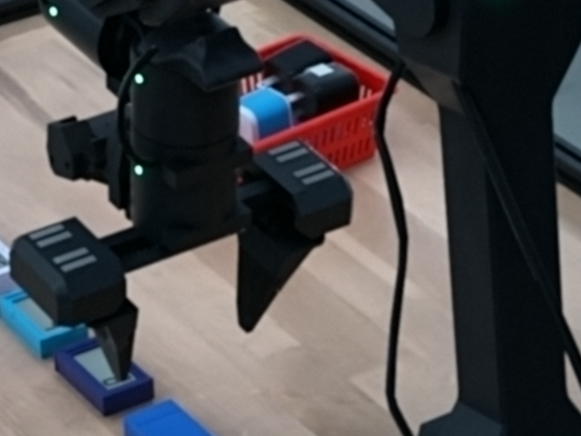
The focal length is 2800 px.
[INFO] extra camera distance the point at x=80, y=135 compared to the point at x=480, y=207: 0.28 m
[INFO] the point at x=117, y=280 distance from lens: 1.45 m
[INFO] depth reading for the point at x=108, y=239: 1.47 m
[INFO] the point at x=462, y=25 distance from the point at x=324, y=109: 0.71 m
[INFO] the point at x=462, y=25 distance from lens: 1.16 m
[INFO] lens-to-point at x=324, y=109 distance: 1.86 m
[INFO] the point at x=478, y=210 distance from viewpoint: 1.21 m
